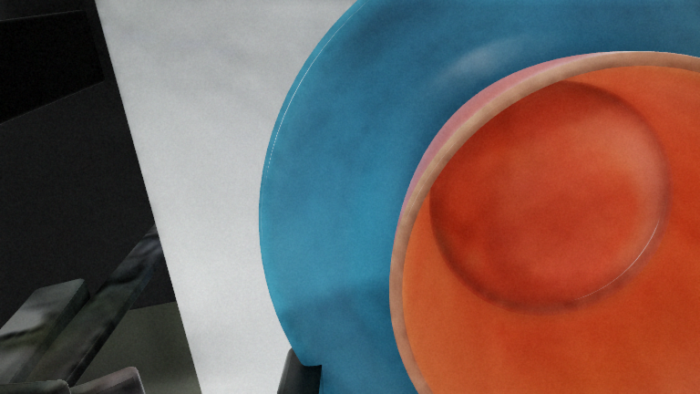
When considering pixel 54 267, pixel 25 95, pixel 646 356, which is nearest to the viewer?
pixel 646 356

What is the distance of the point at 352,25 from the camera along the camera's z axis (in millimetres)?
132

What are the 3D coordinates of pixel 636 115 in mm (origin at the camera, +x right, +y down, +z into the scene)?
(47, -13, 138)

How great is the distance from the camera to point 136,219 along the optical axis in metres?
0.84

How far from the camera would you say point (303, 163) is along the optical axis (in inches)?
5.54

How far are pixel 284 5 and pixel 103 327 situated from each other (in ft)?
0.46

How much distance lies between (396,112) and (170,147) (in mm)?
140

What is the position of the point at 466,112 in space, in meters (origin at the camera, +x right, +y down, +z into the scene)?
(0.015, -0.011, 0.105)

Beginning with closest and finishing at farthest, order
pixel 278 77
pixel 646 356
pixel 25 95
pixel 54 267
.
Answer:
pixel 646 356
pixel 278 77
pixel 25 95
pixel 54 267

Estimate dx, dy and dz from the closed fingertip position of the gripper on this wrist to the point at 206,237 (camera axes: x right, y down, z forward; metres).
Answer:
(-0.081, -0.022, 0.105)

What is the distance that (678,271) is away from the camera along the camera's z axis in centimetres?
13.7

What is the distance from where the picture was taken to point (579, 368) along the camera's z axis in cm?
13.5

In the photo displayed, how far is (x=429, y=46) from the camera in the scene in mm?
139

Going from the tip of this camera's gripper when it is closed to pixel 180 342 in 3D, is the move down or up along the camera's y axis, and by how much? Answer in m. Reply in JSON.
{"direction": "down", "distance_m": 0.154}

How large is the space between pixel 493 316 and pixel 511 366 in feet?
0.04

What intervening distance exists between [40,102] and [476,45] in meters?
0.57

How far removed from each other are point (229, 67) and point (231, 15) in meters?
0.02

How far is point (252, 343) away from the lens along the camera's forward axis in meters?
0.28

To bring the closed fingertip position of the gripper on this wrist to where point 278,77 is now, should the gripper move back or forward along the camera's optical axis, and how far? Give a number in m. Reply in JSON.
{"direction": "forward", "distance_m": 0.091}

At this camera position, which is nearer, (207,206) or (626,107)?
(626,107)

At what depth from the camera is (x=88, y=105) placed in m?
0.81

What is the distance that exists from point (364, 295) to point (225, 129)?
0.420 feet

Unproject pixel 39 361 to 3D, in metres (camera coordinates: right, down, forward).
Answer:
(-0.107, 0.057, 0.289)

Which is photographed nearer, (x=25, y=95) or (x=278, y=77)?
(x=278, y=77)

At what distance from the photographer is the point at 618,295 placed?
145 mm

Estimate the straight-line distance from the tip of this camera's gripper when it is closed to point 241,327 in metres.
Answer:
0.13

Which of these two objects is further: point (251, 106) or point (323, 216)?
point (251, 106)
